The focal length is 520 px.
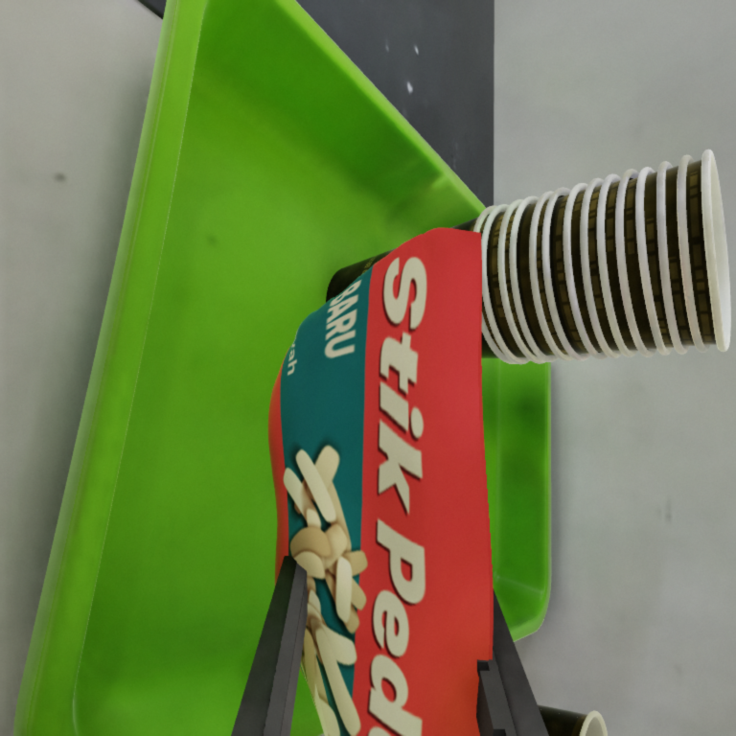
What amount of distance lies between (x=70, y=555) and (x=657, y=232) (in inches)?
7.70

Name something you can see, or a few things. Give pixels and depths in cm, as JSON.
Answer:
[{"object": "red snack bag", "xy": [419, 531], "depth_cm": 11.1}]

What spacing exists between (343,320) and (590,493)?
356 millimetres

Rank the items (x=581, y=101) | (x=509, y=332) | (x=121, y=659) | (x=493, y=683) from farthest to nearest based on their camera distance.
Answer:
(x=581, y=101) > (x=509, y=332) > (x=121, y=659) > (x=493, y=683)

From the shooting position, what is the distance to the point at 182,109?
0.16 metres

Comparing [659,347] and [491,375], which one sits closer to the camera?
[659,347]

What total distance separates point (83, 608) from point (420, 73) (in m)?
0.40

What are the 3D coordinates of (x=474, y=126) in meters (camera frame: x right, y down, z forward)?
(0.095, -0.214, 0.460)

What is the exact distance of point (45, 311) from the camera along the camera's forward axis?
0.17 metres

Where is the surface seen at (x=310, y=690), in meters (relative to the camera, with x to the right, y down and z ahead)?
(-0.015, 0.085, 0.136)

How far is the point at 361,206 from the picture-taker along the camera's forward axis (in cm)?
30.5

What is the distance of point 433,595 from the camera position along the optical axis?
0.358ft

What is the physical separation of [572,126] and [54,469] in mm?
492

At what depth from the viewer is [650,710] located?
361 mm

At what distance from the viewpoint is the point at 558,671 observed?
1.313ft

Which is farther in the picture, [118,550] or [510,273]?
[510,273]

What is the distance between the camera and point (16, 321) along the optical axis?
0.16 m

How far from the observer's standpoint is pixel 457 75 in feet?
1.44
